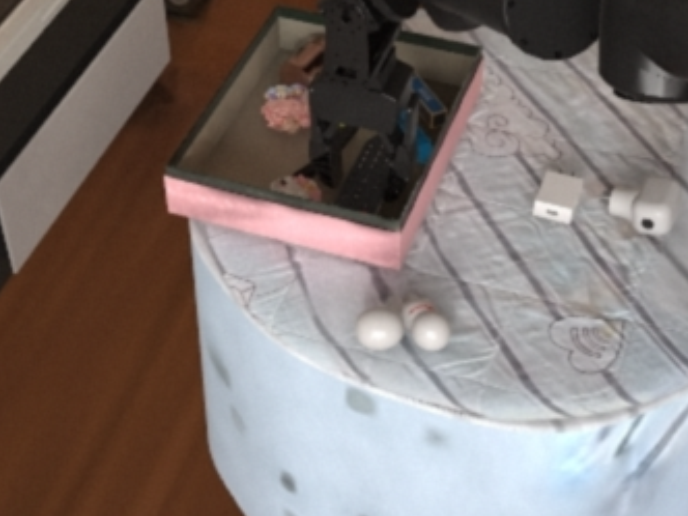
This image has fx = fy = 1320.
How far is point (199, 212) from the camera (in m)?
1.29
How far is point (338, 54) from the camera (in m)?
1.14
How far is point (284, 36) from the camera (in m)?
1.48
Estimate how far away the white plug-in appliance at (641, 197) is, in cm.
121.8
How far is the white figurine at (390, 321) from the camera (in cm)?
113.9
